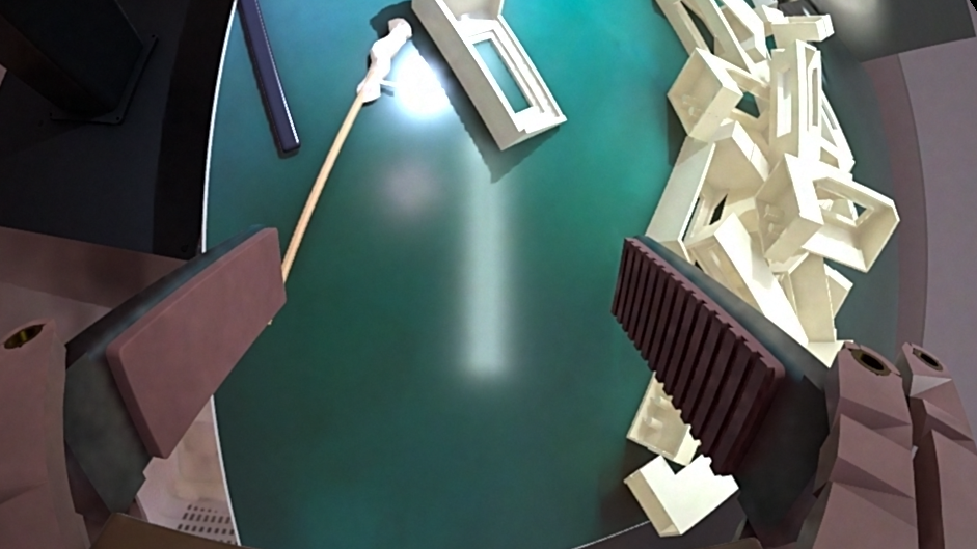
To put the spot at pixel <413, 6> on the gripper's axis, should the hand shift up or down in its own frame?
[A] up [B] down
A
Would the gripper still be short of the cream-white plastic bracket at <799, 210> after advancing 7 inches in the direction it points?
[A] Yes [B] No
B
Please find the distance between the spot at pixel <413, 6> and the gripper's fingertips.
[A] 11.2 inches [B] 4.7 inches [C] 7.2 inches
C
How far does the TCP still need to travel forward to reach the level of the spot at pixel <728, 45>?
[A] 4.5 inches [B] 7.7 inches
B
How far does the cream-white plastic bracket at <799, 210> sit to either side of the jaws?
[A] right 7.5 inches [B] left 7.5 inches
A
